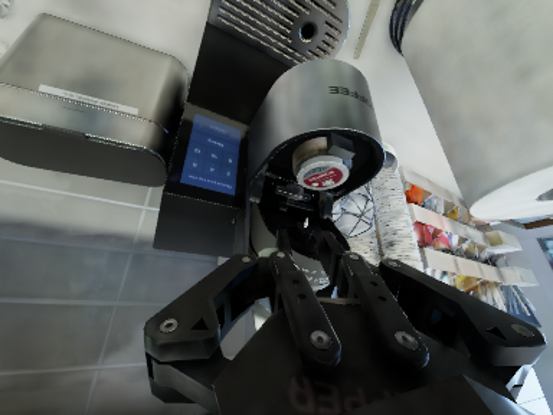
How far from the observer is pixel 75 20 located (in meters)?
0.36

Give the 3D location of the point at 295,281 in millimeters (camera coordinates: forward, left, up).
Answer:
(91, -7, -30)

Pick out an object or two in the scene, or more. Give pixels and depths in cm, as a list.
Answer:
- metallic box (68,90): 31.3 cm

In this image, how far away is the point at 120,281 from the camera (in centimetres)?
45.3

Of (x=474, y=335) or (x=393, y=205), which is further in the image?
(x=393, y=205)

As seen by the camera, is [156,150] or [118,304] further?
[118,304]

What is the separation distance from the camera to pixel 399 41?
0.37 m

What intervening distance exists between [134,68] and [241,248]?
0.37m

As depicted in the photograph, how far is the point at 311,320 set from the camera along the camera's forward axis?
0.07m

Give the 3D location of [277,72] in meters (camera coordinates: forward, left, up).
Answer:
(0.370, 0.001, 0.219)

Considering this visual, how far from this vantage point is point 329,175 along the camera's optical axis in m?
0.23

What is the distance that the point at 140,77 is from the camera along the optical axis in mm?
367

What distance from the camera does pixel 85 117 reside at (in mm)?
307

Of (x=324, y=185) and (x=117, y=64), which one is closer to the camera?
(x=324, y=185)

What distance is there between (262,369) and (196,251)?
367 millimetres

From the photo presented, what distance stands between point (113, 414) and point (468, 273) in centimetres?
92.3

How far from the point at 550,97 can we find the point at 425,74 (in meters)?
0.14

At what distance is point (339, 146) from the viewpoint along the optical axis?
0.676ft
